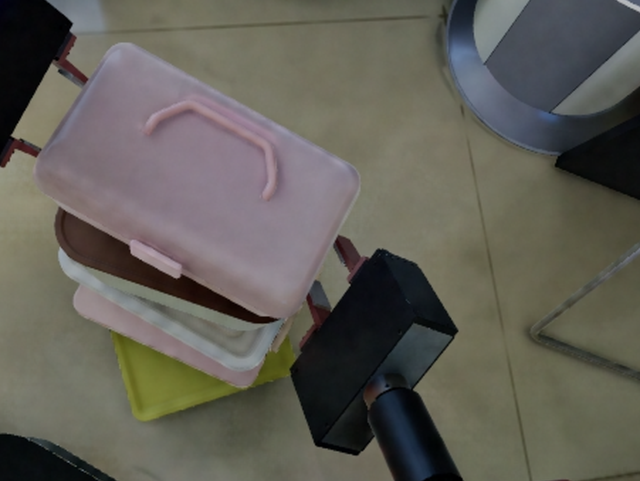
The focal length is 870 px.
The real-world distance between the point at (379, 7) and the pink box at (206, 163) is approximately 86 cm.
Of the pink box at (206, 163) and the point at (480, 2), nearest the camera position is the pink box at (206, 163).
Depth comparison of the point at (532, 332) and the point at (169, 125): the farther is the point at (532, 332).
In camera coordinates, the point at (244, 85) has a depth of 142 cm.
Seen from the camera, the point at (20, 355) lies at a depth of 126 cm.
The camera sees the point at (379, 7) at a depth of 149 cm.
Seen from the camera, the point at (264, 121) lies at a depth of 74 cm.
